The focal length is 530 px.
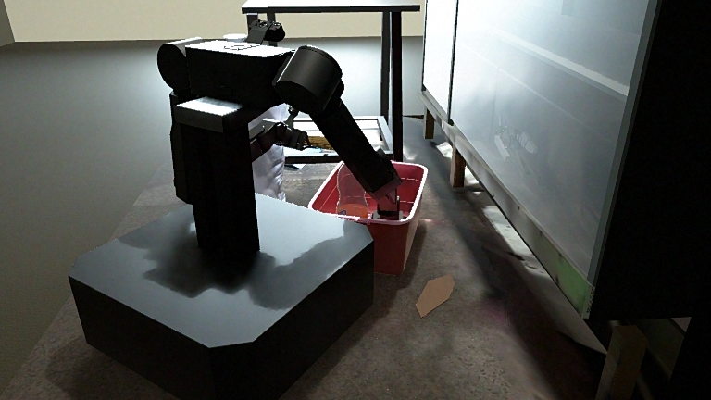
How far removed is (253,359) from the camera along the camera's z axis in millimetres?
1089

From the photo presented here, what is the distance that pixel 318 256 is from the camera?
4.479 ft

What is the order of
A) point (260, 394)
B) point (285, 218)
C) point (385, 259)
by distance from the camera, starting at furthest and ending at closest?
1. point (385, 259)
2. point (285, 218)
3. point (260, 394)

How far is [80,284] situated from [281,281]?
484mm

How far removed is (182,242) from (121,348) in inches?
12.03

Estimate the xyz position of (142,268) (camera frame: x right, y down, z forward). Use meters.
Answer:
(-0.529, 0.171, 1.313)

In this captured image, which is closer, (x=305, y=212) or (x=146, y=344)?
(x=146, y=344)

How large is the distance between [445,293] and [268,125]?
766 mm

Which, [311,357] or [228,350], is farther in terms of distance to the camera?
[311,357]

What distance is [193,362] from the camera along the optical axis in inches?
43.55

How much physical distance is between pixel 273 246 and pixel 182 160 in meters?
0.359

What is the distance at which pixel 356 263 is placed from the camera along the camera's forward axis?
1.380 metres

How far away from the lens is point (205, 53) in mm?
1253

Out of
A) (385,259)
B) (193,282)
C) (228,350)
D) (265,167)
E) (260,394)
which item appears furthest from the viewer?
(265,167)

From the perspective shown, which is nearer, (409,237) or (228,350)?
(228,350)

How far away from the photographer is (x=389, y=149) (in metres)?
2.374

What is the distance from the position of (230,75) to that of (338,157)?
3.642ft

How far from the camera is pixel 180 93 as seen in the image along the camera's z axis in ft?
4.560

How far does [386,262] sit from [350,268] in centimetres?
35.3

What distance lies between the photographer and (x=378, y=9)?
2.061 m

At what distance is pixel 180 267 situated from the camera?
51.98 inches

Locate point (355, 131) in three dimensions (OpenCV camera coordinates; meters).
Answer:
(-0.001, -0.167, 1.297)

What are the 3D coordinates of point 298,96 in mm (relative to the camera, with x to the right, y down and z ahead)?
(-126, -229, 1176)
